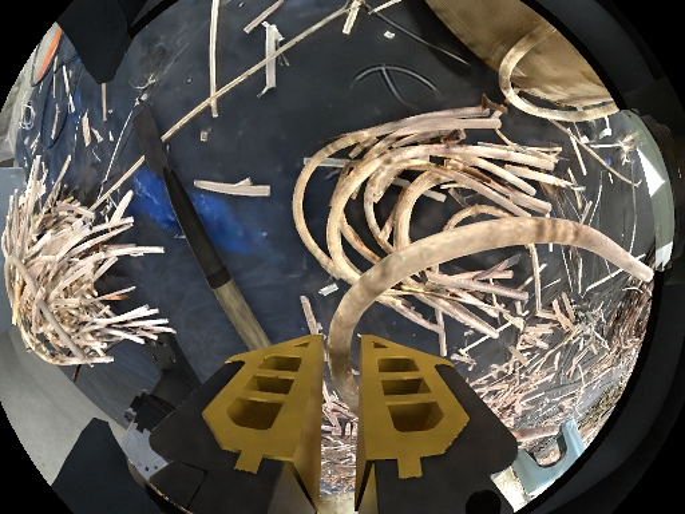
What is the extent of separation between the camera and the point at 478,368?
334mm

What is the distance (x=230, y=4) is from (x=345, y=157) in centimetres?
20.8

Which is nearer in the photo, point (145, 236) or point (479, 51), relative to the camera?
point (479, 51)

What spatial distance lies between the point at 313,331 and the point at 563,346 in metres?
0.436

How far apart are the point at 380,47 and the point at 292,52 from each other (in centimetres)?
7.9

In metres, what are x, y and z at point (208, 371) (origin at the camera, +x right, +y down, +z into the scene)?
(-0.217, 0.184, 0.345)

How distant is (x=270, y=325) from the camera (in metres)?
0.298

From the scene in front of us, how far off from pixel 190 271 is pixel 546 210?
41.1 cm

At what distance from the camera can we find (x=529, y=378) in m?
0.352

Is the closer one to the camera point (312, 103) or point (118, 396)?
point (312, 103)

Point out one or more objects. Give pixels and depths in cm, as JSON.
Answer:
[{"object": "whitish offcut", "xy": [274, 38], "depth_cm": 16.6}, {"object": "curved rattan strip", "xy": [337, 257], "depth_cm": 19.8}, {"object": "long curved cane", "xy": [412, 257], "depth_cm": 6.6}, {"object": "wooden handled knife", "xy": [206, 259], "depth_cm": 23.4}]

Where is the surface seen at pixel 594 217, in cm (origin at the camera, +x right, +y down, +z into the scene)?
(34.8, -5.4, 22.8)

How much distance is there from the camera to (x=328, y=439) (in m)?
0.427

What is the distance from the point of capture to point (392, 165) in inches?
7.12

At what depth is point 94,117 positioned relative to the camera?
181 mm

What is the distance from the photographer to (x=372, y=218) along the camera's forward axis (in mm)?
209

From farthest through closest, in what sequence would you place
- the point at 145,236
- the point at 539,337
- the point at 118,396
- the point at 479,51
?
1. the point at 118,396
2. the point at 539,337
3. the point at 145,236
4. the point at 479,51

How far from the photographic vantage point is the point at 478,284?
0.189 meters
